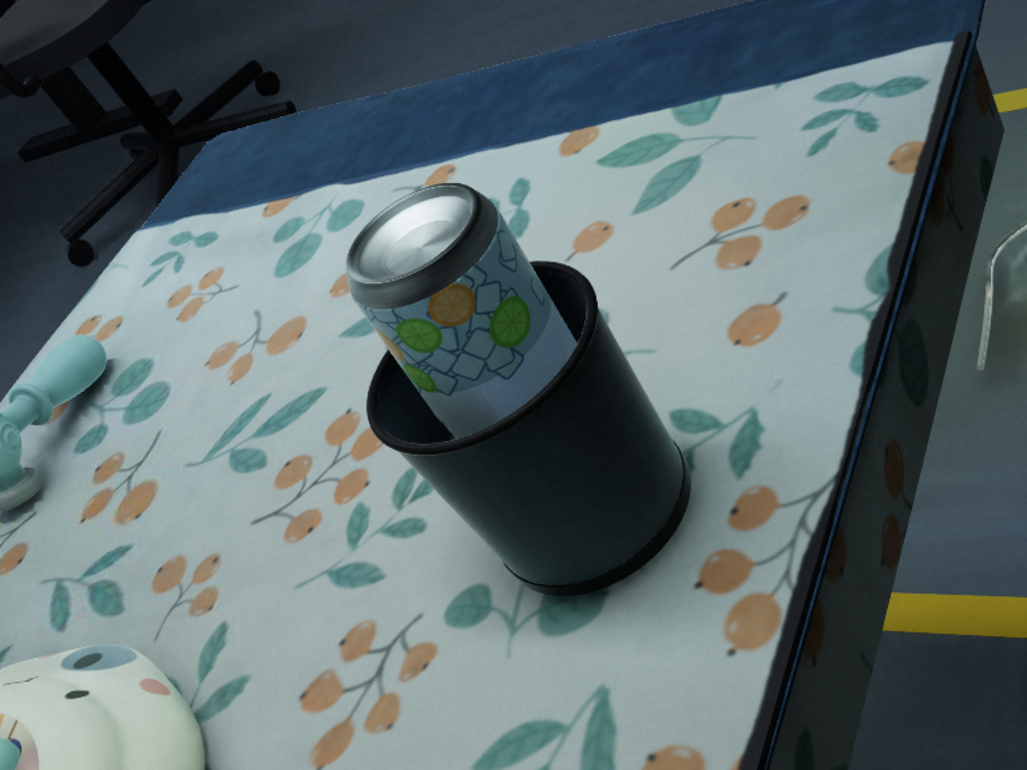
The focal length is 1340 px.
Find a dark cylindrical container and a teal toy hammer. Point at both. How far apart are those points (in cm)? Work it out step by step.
Dark cylindrical container: pixel (621, 492), depth ≈ 47.1 cm
Teal toy hammer: pixel (48, 380), depth ≈ 78.7 cm
Difference in the image plane ≈ 31.2 cm
Depth difference = 78.7 − 47.1 = 31.6 cm
Straight-line distance = √(difference in the image plane² + depth difference²) = √(31.2² + 31.6²) = 44.4 cm
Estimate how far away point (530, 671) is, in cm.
48.4
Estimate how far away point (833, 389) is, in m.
0.51
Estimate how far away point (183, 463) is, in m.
0.71
